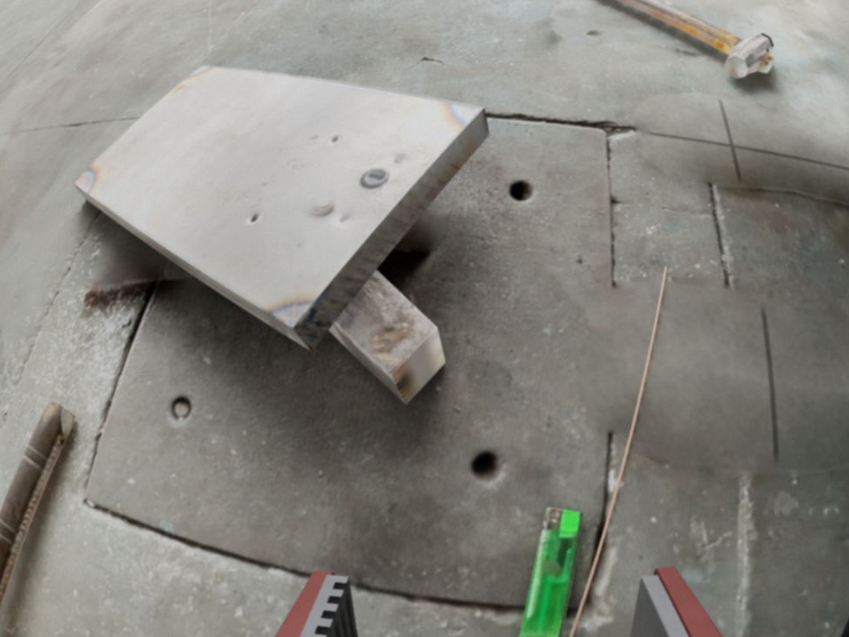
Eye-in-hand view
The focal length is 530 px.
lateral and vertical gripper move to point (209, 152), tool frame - Left by 0.23 m and up by 0.14 m
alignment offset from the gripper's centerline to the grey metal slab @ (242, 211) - Left by 0.17 m and up by 0.09 m
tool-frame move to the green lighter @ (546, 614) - Right by 0.03 m, down by 0.13 m and forward by 0.15 m
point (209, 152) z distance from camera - 0.39 m
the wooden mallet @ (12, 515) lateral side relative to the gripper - Left
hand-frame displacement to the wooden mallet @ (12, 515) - Left by 0.34 m, down by 0.12 m and forward by 0.16 m
